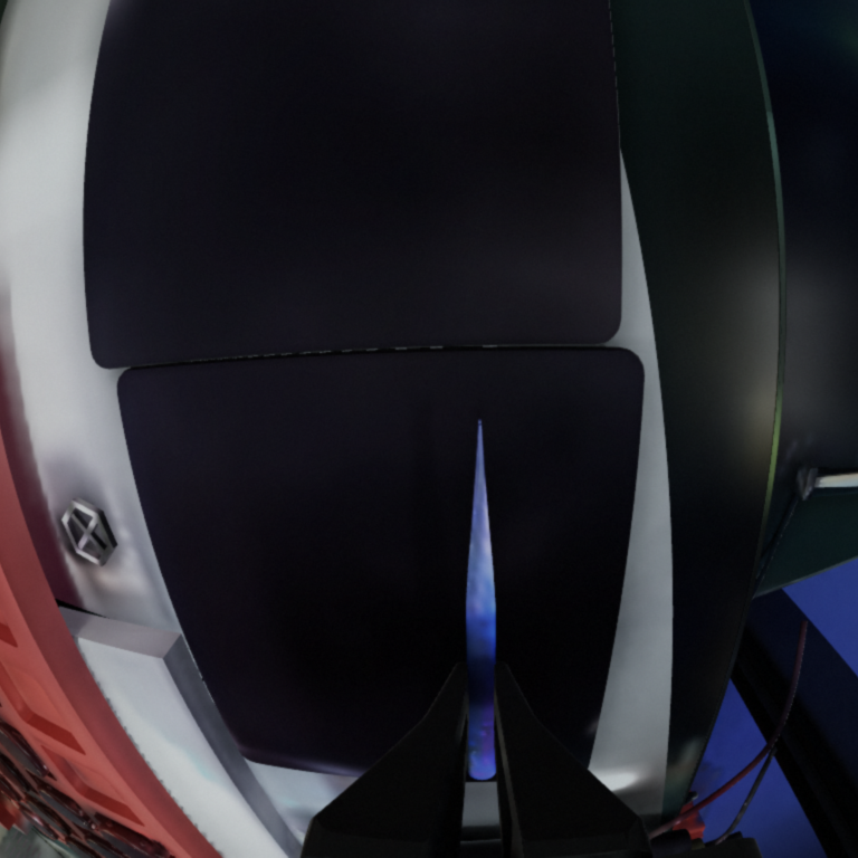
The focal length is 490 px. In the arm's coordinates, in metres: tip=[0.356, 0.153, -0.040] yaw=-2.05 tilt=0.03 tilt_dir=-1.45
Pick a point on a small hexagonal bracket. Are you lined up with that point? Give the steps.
Small hexagonal bracket: pixel (92, 526)
Going straight down, the gripper lands at: (480, 643)
Offset right in the picture ≈ -0.142 m
Offset up in the picture ≈ 0.033 m
Picture right, in the arm's axes = (cos(yaw), sin(yaw)) = (cos(-2.05), sin(-2.05)) = (-0.461, -0.887)
Picture up, in the arm's axes = (-sin(yaw), cos(yaw)) = (0.887, -0.461)
Move = offset right × picture right + offset up × picture up = -0.142 × (-0.461, -0.887) + 0.033 × (0.887, -0.461) = (0.095, 0.111) m
Goal = tip + move = (0.356, 0.153) + (0.095, 0.111) = (0.451, 0.264) m
Distance to move = √(0.095² + 0.111²) = 0.146 m
Lined up (within 0.02 m)? 0.146 ≥ 0.02, so no
